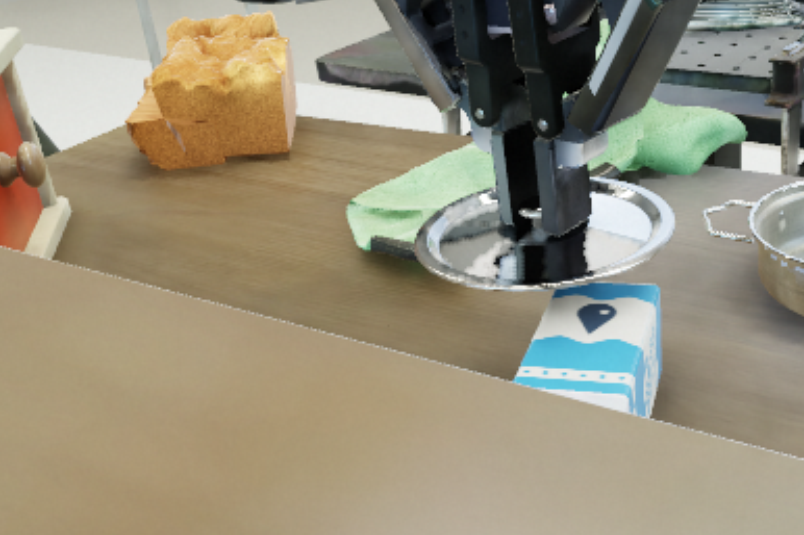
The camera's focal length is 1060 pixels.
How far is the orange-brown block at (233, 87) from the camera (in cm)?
69.8
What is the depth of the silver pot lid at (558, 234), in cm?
39.5
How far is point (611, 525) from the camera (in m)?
0.151
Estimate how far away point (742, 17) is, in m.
0.778
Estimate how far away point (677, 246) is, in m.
0.512
